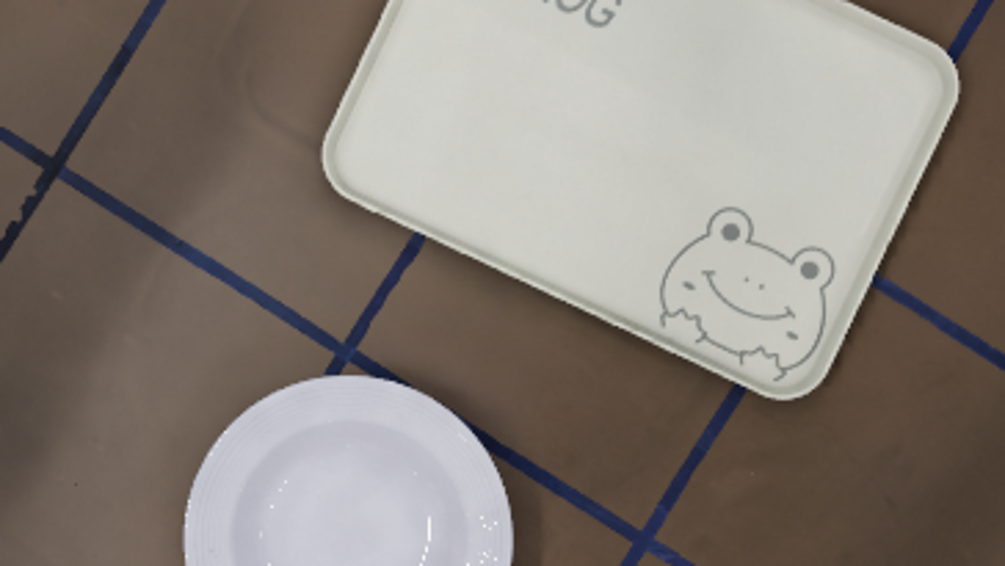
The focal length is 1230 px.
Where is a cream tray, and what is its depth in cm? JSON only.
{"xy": [677, 59], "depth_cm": 84.5}
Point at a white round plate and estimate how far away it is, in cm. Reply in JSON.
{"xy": [329, 539], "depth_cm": 85.3}
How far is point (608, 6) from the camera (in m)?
0.845
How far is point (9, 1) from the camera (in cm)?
85.5
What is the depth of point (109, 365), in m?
0.858
